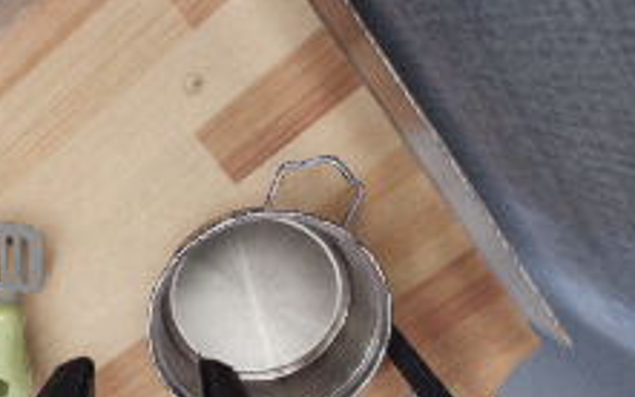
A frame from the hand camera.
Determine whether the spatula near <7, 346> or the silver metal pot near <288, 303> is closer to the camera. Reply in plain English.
The spatula is in front.
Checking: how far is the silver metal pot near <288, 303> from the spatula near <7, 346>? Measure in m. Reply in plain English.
Straight line: 0.129 meters.
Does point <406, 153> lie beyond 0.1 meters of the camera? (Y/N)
Y
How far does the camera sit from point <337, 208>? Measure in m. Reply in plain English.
0.228 meters from the camera.
